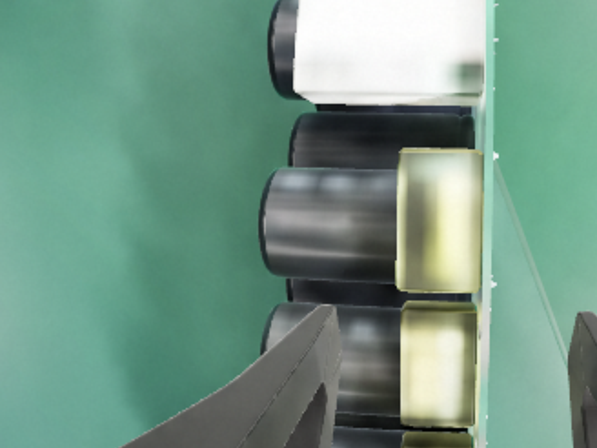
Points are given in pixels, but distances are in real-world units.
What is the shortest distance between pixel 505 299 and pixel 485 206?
0.181m

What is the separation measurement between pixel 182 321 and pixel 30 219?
0.106 meters

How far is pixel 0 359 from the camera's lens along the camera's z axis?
321mm

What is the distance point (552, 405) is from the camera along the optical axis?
29.0 centimetres

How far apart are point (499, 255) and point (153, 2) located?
0.231 m

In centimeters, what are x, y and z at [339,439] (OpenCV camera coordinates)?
(1.0, 7.1, 18.3)

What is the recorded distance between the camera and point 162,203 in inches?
11.93

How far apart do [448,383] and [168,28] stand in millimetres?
236

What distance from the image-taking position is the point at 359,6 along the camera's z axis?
13.7 cm

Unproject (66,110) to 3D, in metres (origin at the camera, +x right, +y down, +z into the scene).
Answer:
(-0.133, -0.058, 0.306)

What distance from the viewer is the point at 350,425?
20.2cm

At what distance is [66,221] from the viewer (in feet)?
1.016

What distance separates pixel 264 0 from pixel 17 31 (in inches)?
6.05

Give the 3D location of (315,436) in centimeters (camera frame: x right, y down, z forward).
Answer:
(0.2, 3.7, 9.7)

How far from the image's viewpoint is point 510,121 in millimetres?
282

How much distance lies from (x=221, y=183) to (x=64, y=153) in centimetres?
9.4

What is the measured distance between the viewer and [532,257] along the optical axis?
0.937 ft

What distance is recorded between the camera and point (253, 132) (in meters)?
0.295
